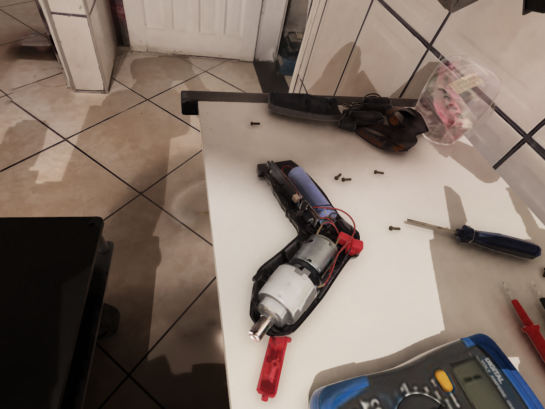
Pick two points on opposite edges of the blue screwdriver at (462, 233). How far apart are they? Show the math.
Physical span ≈ 13.3 cm
Edge pixels: (406, 219), (541, 253)
Span in the image = √((541 − 406)² + (253 − 219)²) = 139 px
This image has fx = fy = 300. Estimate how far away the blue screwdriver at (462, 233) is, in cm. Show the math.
Distance = focal length × physical span / span in the image = 300 × 13.3 / 139 = 28.7 cm
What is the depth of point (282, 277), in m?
0.215
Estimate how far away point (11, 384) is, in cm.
39.8
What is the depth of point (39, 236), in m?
0.531
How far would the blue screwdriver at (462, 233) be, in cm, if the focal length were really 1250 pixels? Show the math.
Distance = focal length × physical span / span in the image = 1250 × 13.3 / 139 = 119.6 cm
